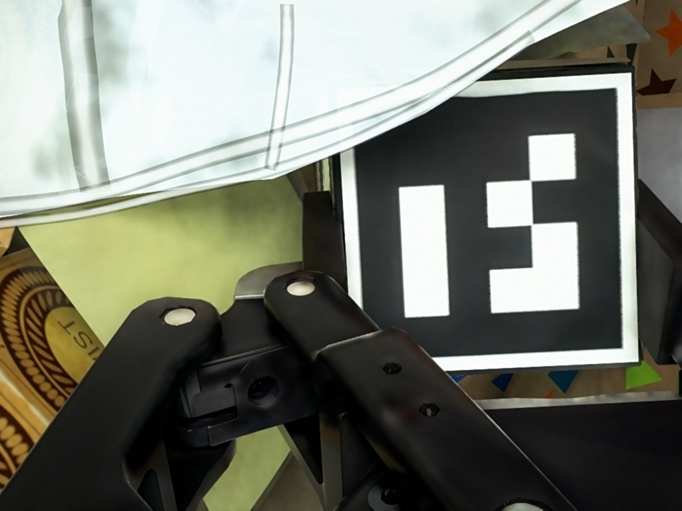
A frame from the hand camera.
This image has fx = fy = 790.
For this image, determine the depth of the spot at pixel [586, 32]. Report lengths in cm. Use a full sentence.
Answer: The z-distance from the camera to the spot at pixel [586, 32] is 16.1 cm.
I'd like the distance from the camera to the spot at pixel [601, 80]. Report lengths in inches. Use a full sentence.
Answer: The spot at pixel [601, 80] lies at roughly 5.7 in from the camera.
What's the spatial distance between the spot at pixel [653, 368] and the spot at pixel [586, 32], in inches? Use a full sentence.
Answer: Measured point to point, the spot at pixel [653, 368] and the spot at pixel [586, 32] are 3.4 in apart.
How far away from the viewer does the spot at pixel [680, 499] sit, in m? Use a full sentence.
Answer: The spot at pixel [680, 499] lies at roughly 0.086 m from the camera.
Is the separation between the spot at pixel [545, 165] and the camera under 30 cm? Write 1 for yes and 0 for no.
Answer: 1
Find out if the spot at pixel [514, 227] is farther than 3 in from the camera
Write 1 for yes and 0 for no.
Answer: 1
